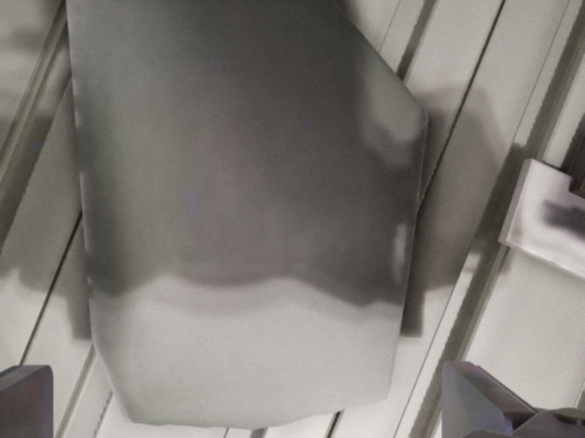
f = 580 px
### How far do you reckon pixel column 91, row 267 is from pixel column 155, row 359? Measure in mm.
31 millimetres.

### Pixel column 155, row 359 — depth?
1) 79 millimetres
2) 22 millimetres
3) 151 millimetres
4) 41 millimetres
3) 151 millimetres

### Give me the range from the camera to the grey faceted block located at column 242, row 242.
1) 266 millimetres
2) 149 millimetres
3) 476 millimetres
2) 149 millimetres

### Say the depth of pixel column 311, row 7.
1) 325 millimetres
2) 151 millimetres
2) 151 millimetres

### What's the depth to pixel column 70, row 239?
1) 167 millimetres
2) 362 millimetres
1) 167 millimetres

### How far from the camera would you say pixel column 91, row 267 is?
1) 159 millimetres
2) 338 millimetres
3) 1520 millimetres
4) 716 millimetres
1) 159 millimetres

